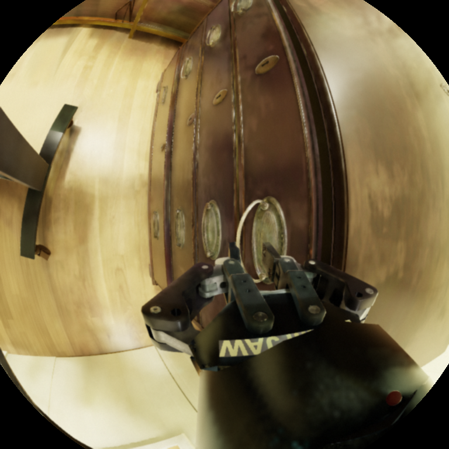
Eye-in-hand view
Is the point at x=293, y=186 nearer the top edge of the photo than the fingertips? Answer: yes
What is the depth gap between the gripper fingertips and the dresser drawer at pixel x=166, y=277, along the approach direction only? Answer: around 315 mm
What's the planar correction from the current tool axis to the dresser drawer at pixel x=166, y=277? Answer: 191 mm left, then 236 mm down
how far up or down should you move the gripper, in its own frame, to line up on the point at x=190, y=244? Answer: 81 mm down
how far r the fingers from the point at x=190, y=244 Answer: around 250 mm
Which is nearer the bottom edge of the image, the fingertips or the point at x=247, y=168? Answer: the fingertips
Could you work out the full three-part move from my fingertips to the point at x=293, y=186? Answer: 50 mm right, then 61 mm up, then 23 mm forward
